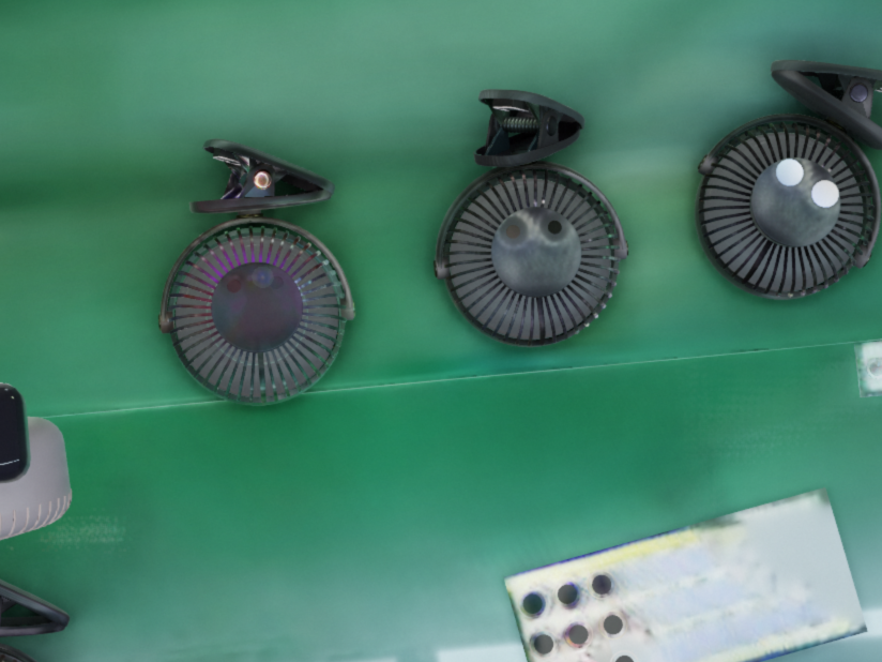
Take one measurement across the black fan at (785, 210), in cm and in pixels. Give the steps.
Actual size ≈ 20.1 cm
Edges: (769, 298), (815, 61)
Size in the image = √((815 - 769)² + (298 - 61)²) = 241 px
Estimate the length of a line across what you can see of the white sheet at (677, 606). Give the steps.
Actual size ≈ 28.3 cm
Edges: (524, 650), (846, 558)
Size in the image = √((846 - 524)² + (650 - 558)²) = 335 px
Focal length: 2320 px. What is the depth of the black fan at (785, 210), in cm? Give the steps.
Distance = focal length × actual size / size in the image = 2320 × 20.1 / 241 = 193.5 cm
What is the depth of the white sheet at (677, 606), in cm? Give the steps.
Distance = focal length × actual size / size in the image = 2320 × 28.3 / 335 = 196.0 cm
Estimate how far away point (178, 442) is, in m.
1.94
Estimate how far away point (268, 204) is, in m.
1.90
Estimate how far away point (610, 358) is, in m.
1.97
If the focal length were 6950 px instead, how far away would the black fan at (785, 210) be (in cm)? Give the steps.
Distance = focal length × actual size / size in the image = 6950 × 20.1 / 241 = 579.6 cm
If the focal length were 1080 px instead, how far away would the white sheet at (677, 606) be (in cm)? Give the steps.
Distance = focal length × actual size / size in the image = 1080 × 28.3 / 335 = 91.2 cm
